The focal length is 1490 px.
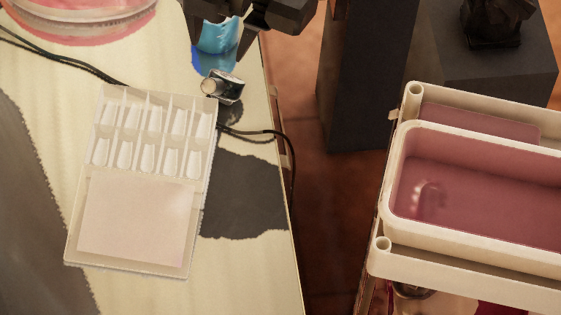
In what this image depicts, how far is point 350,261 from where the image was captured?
101.06 inches

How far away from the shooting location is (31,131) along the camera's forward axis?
167.9cm

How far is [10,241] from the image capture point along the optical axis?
5.251 ft

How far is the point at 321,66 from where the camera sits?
104.49 inches

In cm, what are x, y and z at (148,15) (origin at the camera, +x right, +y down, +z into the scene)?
(-15.8, -17.0, 177.9)

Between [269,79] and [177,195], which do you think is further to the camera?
[269,79]

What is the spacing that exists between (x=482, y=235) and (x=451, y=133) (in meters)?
0.129

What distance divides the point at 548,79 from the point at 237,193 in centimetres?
41.3

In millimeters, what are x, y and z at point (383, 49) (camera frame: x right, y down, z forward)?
(168, -178, 2436)

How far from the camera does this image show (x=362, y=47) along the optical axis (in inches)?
95.44

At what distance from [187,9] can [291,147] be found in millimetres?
271

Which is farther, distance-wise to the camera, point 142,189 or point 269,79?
point 269,79

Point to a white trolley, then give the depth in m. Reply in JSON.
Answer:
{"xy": [516, 292], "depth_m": 1.527}

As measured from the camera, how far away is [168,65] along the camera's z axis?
1.741m

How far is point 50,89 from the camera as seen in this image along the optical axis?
1712 millimetres

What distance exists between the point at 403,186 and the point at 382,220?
0.153 feet

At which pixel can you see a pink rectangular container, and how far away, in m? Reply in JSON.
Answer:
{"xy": [514, 229], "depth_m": 1.594}

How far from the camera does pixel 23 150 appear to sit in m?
1.665
